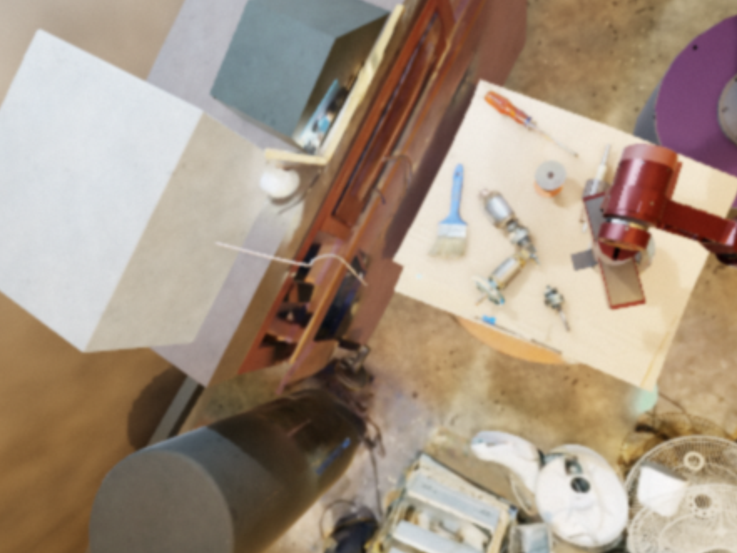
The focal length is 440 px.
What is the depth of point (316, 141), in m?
0.76
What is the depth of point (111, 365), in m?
1.40
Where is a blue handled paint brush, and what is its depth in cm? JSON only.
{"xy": [455, 236], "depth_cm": 95.7}
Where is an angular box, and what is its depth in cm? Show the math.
Pixel: (284, 34)
Endpoints: (234, 33), (364, 96)
Apparent span = √((364 − 234)² + (96 − 33)²) = 144 px
Actual span ≈ 22.7 cm
Distance from the camera = focal length × actual span ÷ apparent span = 440 × 22.7 ÷ 144 = 69.4 cm
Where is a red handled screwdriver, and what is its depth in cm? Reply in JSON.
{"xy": [508, 111], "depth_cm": 94.3}
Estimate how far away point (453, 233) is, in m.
0.96
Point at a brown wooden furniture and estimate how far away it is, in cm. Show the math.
Pixel: (411, 89)
Endpoints: (350, 223), (446, 38)
Apparent span = √((446 − 350)² + (223 − 38)²) = 208 px
Actual span ≈ 48.6 cm
Distance from the camera = focal length × actual span ÷ apparent span = 440 × 48.6 ÷ 208 = 102.8 cm
